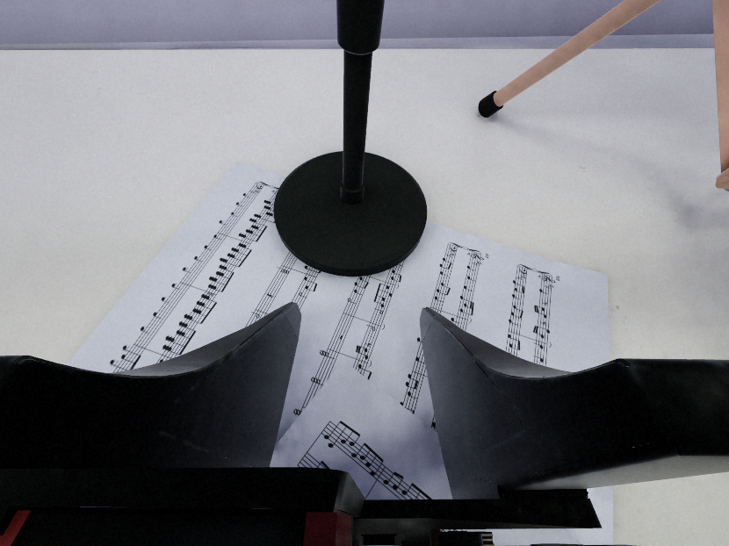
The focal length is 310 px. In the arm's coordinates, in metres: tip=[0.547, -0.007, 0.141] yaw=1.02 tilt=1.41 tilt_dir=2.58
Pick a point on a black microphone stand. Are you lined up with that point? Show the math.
Black microphone stand: pixel (359, 204)
Where the gripper would land, going straight down: (355, 337)
Error right in the image ≈ 0.000 m
Error up in the image ≈ 0.092 m
Image right, in the arm's axes = (cos(yaw), sin(yaw)) = (cos(1.02), sin(1.02)) = (0.523, 0.852)
Image up, in the arm's axes = (-sin(yaw), cos(yaw)) = (-0.852, 0.523)
Move = error right × image right + error up × image up = 0.000 × (0.523, 0.852) + 0.092 × (-0.852, 0.523) = (-0.078, 0.048) m
Target = tip + move = (0.547, -0.007) + (-0.078, 0.048) = (0.469, 0.041) m
Length of the move = √((-0.078)² + 0.048²) = 0.092 m
Lined up (within 0.02 m)? 0.092 ≥ 0.02, so no
